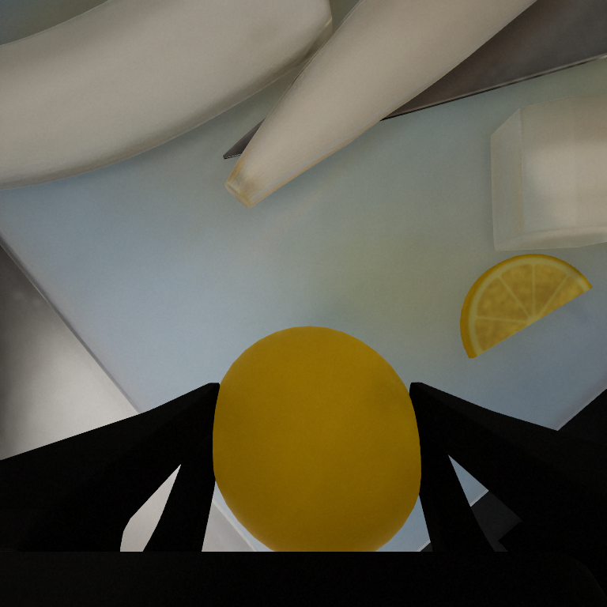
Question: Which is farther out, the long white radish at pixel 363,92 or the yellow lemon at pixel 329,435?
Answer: long white radish

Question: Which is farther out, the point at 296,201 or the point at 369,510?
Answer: point at 296,201

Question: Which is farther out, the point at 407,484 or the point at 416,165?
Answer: point at 416,165

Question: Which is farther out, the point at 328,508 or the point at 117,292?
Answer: point at 117,292

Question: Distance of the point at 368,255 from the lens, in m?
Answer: 0.188

